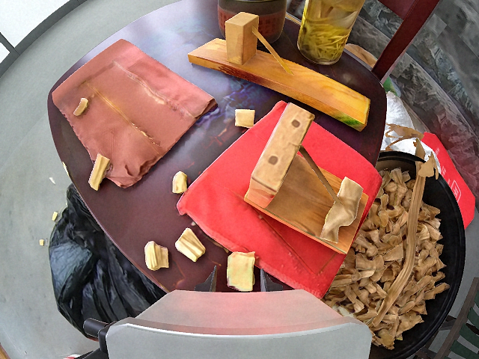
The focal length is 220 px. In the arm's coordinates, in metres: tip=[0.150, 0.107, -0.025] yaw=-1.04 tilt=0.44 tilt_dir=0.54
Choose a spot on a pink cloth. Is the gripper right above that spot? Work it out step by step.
Pink cloth: pixel (144, 104)
Spot straight below the gripper: (238, 268)
Offset right in the image ≈ -0.111 m
Offset up in the image ≈ 0.176 m
Image right, in the arm's axes = (cos(yaw), sin(yaw)) = (cos(-1.04), sin(-1.04)) = (0.506, -0.862)
Image up, in the arm's axes = (-sin(yaw), cos(yaw)) = (0.862, 0.506)
Move = offset right · image right + offset up · image up = -0.111 · (0.506, -0.862) + 0.176 · (0.862, 0.506) = (0.096, 0.185) m
Goal = tip + move = (0.150, 0.107) + (0.096, 0.185) = (0.246, 0.292) m
Length of the move = √(0.096² + 0.185²) = 0.208 m
Lined up (within 0.02 m)? 0.208 ≥ 0.02, so no
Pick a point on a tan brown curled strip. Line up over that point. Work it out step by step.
Tan brown curled strip: pixel (384, 215)
Spot straight below the gripper: (238, 268)
Offset right in the image ≈ 0.221 m
Offset up in the image ≈ 0.047 m
Image right, in the arm's axes = (cos(yaw), sin(yaw)) = (cos(-1.04), sin(-1.04)) = (0.506, -0.862)
Image up, in the arm's axes = (-sin(yaw), cos(yaw)) = (0.862, 0.506)
Move = offset right · image right + offset up · image up = 0.221 · (0.506, -0.862) + 0.047 · (0.862, 0.506) = (0.152, -0.167) m
Goal = tip + move = (0.150, 0.107) + (0.152, -0.167) = (0.302, -0.060) m
Length of the move = √(0.152² + (-0.167)²) = 0.226 m
Lined up before moving (within 0.02 m)? 0.226 ≥ 0.02, so no
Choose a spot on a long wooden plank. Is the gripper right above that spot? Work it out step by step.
Long wooden plank: pixel (239, 48)
Spot straight below the gripper: (238, 268)
Offset right in the image ≈ 0.001 m
Offset up in the image ≈ 0.223 m
Image right, in the arm's axes = (cos(yaw), sin(yaw)) = (cos(-1.04), sin(-1.04)) = (0.506, -0.862)
Image up, in the arm's axes = (-sin(yaw), cos(yaw)) = (0.862, 0.506)
Move = offset right · image right + offset up · image up = 0.001 · (0.506, -0.862) + 0.223 · (0.862, 0.506) = (0.193, 0.112) m
Goal = tip + move = (0.150, 0.107) + (0.193, 0.112) = (0.343, 0.219) m
Length of the move = √(0.193² + 0.112²) = 0.223 m
Lined up (within 0.02 m)? 0.223 ≥ 0.02, so no
